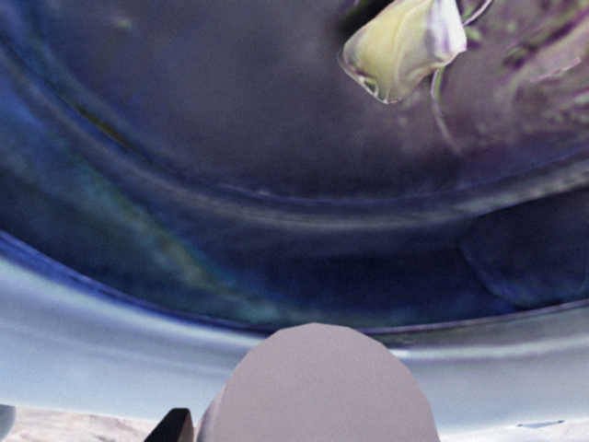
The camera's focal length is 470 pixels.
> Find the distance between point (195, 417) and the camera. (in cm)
Roughly 29.4 centimetres.
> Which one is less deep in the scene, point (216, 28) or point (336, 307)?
Point (216, 28).
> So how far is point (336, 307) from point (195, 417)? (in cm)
Roughly 14.9 centimetres.
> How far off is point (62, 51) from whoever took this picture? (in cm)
Roughly 23.5 centimetres.
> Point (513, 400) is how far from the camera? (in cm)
Roughly 28.4 centimetres.
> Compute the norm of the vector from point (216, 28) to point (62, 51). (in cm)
Roughly 7.9 centimetres.
